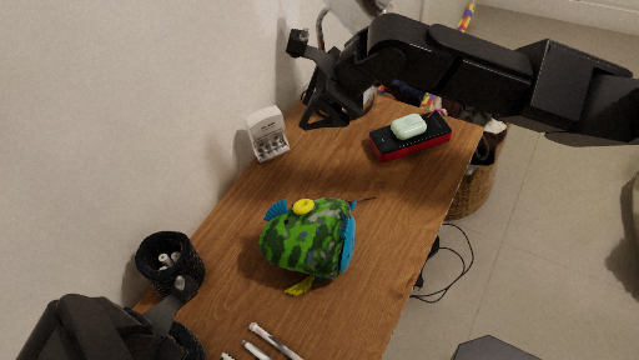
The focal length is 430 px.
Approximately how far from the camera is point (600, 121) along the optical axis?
57.6cm

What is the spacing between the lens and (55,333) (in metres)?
0.369

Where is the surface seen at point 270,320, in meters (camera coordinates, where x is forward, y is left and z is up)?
(0.666, 0.076, -0.217)

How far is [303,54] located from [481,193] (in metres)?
1.208

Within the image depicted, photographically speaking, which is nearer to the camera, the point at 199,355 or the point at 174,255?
the point at 199,355

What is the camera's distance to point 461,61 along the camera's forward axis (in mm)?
543

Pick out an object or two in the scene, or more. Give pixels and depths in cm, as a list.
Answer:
- green plush toy [295,236]: 63.2 cm
- pale green earbud case [409,129]: 80.6 cm
- white battery charger [272,139]: 85.7 cm

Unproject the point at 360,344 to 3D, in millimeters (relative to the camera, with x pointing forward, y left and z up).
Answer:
(634, -60, -241)

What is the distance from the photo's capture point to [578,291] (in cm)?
146.9

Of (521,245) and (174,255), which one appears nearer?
(174,255)

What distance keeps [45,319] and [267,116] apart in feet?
1.590

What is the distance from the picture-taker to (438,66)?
0.549 m

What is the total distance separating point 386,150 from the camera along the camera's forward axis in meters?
0.809

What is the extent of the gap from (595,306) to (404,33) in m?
1.353

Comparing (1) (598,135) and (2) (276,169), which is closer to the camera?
(1) (598,135)

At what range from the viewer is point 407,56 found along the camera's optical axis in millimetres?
541

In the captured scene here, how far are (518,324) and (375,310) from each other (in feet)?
3.242

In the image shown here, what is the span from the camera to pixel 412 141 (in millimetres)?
817
